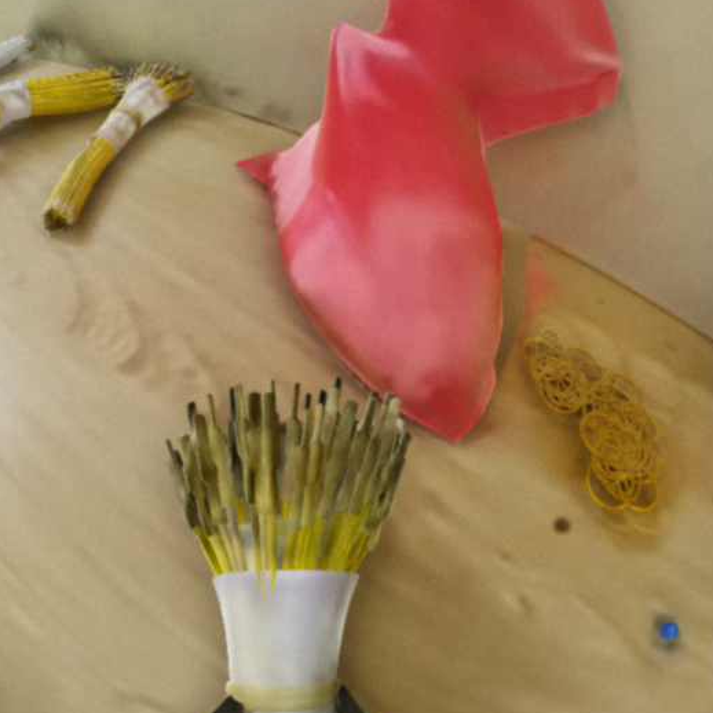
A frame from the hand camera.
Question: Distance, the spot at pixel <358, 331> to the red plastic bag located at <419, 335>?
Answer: 0.7 inches

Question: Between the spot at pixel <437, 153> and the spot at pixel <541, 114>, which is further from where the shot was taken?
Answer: The spot at pixel <541, 114>

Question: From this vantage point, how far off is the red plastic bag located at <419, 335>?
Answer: 5.4 inches

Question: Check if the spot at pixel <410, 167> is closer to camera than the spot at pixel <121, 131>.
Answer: Yes

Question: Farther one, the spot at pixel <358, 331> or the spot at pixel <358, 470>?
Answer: The spot at pixel <358, 331>

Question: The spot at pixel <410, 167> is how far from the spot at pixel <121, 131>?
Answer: 5.9 inches

